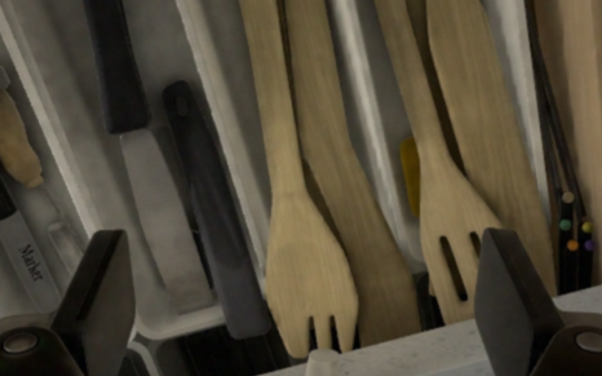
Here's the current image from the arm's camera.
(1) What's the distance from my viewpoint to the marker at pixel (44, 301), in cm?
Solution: 55.6 cm
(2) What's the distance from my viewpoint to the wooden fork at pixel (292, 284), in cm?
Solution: 51.9 cm
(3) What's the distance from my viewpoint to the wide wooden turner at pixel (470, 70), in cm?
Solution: 49.2 cm
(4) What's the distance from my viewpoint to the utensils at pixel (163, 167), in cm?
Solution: 50.1 cm
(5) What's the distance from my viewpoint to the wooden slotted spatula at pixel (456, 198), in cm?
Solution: 50.7 cm
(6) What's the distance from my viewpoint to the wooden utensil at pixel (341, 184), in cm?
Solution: 50.9 cm
